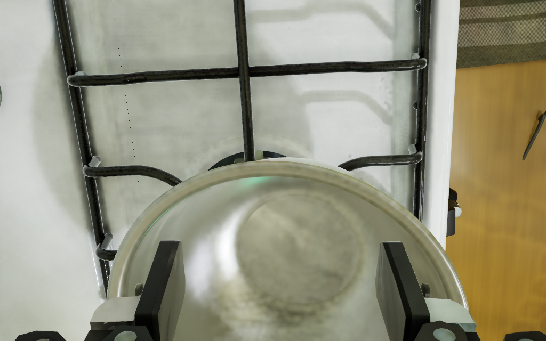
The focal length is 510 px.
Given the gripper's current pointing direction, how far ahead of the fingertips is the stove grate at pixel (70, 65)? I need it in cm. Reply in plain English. About 16.8 centimeters along the axis.
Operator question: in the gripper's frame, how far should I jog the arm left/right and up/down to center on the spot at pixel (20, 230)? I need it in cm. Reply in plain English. Move 18.1 centimeters to the left and 9.6 centimeters down.
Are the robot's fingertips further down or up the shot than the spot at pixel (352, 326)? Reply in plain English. In the shot, the robot's fingertips appear further up.
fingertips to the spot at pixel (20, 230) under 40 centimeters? Yes.
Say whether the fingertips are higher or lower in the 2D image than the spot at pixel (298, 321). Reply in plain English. In the 2D image, the fingertips appear higher than the spot at pixel (298, 321).
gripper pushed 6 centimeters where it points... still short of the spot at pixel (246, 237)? Yes.
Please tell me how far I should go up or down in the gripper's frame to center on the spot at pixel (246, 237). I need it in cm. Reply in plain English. The TCP, moving up or down in the gripper's frame to center on the spot at pixel (246, 237), needs to go 8.6 centimeters down.
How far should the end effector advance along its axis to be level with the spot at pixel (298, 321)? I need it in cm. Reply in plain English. 11.0 centimeters in the pointing direction.
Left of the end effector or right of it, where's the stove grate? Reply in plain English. left
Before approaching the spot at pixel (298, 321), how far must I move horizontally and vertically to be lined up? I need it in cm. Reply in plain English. 1.4 centimeters to the right and 14.1 centimeters down.
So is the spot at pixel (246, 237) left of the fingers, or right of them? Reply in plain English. I'm going with left.
